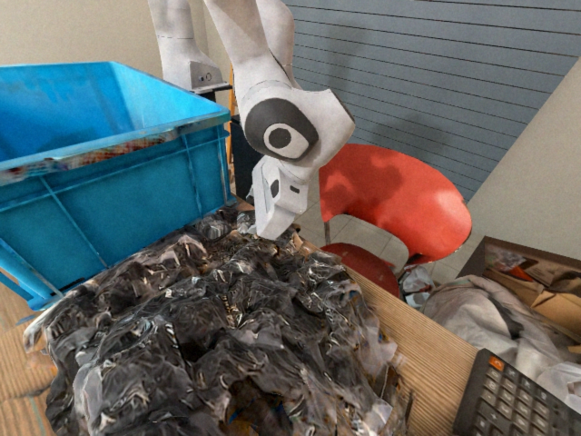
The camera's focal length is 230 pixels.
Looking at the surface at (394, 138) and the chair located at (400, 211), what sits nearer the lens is the chair located at (400, 211).
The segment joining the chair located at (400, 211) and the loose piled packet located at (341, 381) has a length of 27.4 inches.
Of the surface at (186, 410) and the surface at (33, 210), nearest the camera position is the surface at (186, 410).
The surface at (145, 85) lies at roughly 23.9 inches from the camera.
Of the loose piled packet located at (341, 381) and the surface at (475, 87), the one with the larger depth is the surface at (475, 87).
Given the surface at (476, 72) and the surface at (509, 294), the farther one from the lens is the surface at (476, 72).
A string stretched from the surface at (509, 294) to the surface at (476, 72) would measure 52.4 inches.
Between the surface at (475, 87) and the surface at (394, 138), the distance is 21.4 inches.
